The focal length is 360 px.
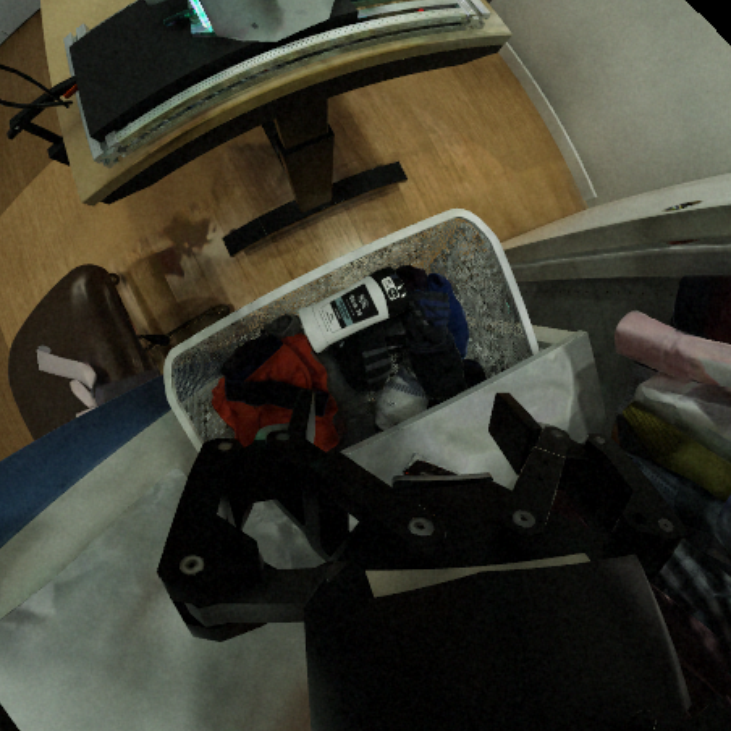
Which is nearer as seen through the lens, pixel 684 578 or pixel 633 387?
pixel 684 578

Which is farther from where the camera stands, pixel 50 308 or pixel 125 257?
pixel 125 257

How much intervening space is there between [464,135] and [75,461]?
4.746ft

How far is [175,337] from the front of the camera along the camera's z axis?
1166mm

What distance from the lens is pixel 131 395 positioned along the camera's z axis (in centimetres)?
37.9

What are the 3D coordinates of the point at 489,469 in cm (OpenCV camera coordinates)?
(14.7, 11.9, 39.6)

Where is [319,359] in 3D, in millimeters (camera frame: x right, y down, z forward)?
(-62, -8, 484)

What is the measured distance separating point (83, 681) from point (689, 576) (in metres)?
0.352

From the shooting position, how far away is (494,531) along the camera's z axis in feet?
0.259

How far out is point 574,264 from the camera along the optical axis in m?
0.544

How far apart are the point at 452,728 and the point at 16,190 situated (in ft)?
6.666

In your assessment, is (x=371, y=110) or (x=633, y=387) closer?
(x=633, y=387)

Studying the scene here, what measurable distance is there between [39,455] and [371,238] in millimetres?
1128

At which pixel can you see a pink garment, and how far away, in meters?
(728, 359), 0.175 meters

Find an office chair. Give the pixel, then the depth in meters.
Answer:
[76,308], 0.683 meters

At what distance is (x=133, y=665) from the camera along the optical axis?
11.9cm

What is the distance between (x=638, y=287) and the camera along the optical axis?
1.569 ft

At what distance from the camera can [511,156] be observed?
115.9cm

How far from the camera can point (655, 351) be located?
0.249 meters
